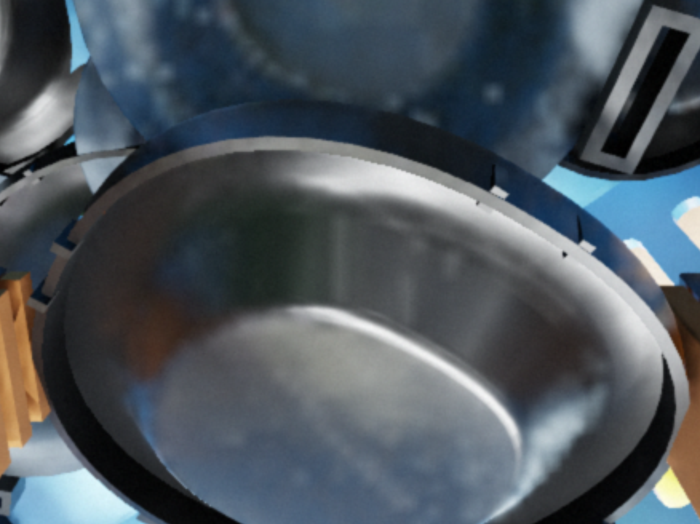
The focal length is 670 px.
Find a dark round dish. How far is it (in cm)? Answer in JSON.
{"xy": [232, 262], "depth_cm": 5.6}
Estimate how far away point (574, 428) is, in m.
0.063
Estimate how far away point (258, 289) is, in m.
0.054
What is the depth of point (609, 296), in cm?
5.7
